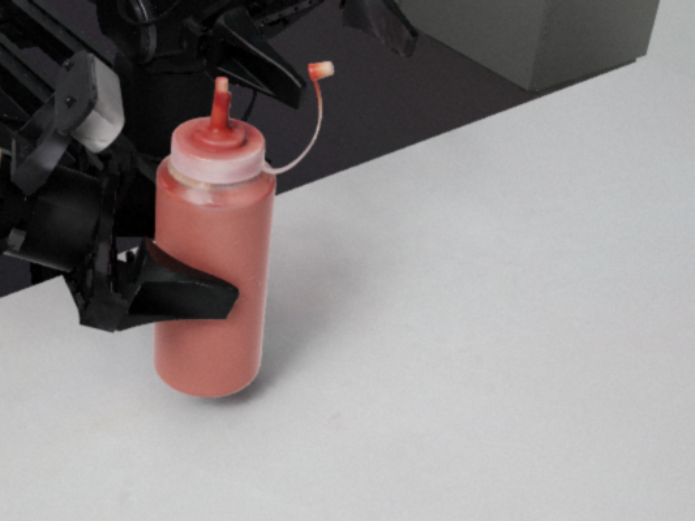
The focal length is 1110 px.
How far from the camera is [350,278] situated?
85.9 cm

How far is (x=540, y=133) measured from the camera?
1077 millimetres

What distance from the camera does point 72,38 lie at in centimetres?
114.2

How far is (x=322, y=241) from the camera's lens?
89.7 centimetres

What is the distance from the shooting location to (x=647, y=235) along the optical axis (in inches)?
37.09

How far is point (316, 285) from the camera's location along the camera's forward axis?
847 mm

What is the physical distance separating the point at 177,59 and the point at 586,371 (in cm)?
38.8

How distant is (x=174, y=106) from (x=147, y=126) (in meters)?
0.033

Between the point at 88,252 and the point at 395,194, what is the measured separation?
1.284 ft

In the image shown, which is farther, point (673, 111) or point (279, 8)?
point (673, 111)

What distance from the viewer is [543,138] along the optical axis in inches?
42.06

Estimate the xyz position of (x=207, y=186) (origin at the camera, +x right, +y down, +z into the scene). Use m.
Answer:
(-0.078, -0.041, 0.626)

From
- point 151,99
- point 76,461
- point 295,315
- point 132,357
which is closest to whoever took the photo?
point 76,461

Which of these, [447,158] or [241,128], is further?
[447,158]

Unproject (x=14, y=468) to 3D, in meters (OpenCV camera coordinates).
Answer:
(-0.201, 0.126, 0.674)

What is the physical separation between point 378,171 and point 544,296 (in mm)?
213

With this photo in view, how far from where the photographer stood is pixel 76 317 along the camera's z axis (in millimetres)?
795

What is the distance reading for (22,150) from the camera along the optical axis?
0.617 m

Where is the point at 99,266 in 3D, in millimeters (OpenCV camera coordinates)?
(-133, 3, 599)

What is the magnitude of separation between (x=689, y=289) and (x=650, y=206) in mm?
123

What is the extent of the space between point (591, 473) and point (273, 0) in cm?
38.9

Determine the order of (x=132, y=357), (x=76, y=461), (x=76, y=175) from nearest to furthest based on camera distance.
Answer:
(x=76, y=175) → (x=76, y=461) → (x=132, y=357)

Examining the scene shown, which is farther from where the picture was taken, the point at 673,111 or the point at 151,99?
the point at 673,111
